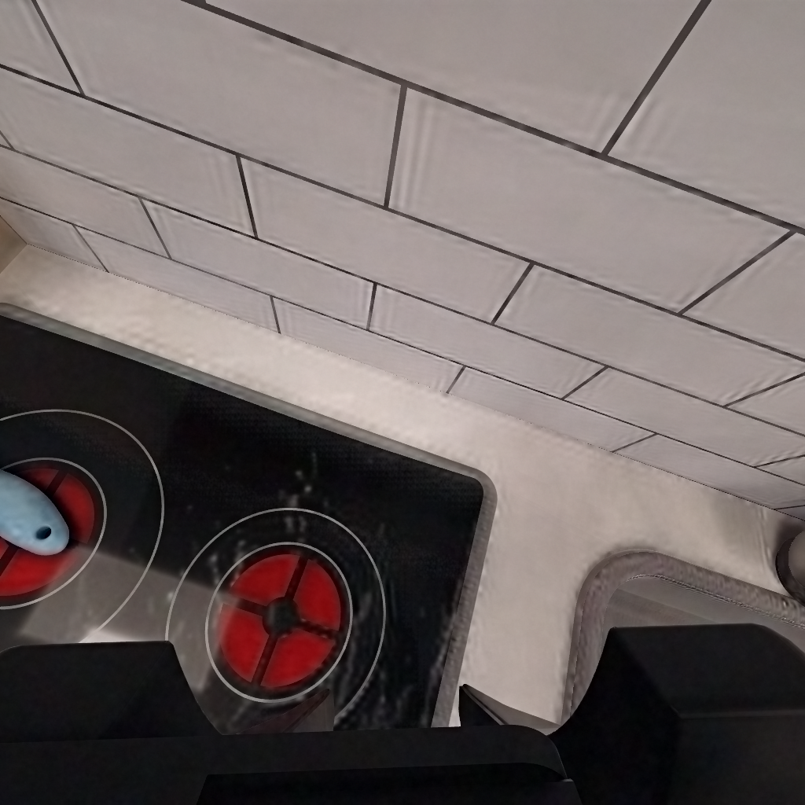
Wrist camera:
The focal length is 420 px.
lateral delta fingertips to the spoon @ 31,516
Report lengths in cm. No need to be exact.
15 cm left.
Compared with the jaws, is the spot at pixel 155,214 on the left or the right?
Left.
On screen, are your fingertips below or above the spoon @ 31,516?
Below.
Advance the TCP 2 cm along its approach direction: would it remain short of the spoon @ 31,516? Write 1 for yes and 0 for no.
1
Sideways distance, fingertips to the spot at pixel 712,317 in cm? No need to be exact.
10 cm right.
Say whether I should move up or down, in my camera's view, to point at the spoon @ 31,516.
Up.
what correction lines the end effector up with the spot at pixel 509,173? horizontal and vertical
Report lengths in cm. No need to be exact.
3 cm right, then 16 cm up.
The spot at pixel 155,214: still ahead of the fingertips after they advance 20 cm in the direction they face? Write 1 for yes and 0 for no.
0
